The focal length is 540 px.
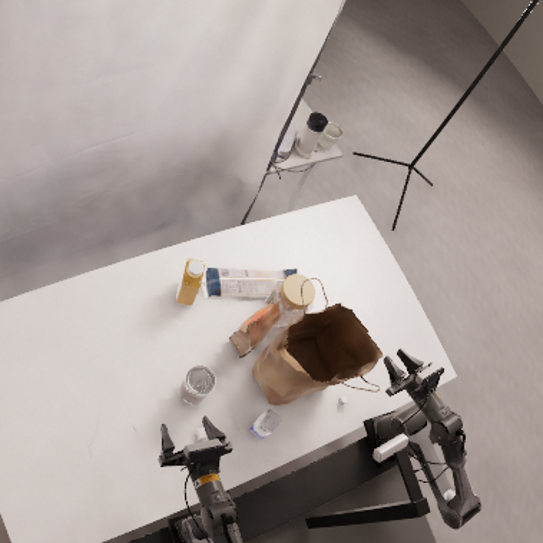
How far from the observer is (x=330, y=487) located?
4.630 ft

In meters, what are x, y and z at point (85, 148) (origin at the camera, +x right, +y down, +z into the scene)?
(-0.527, -0.373, 1.496)

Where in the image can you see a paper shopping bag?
(338,356)

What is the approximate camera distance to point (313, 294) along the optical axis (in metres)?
1.458

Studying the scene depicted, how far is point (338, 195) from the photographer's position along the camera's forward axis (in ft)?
9.505

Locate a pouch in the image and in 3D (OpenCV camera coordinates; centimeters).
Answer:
(267, 318), at (-1.1, 12.3, 141.5)

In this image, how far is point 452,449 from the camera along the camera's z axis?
1.234 meters

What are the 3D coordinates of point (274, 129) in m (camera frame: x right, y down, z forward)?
(0.020, -0.468, 1.764)

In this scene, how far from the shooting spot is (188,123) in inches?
64.54

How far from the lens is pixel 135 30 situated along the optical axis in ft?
4.080

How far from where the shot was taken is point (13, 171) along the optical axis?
4.564 ft

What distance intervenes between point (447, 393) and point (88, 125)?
2026 mm

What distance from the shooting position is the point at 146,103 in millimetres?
1474
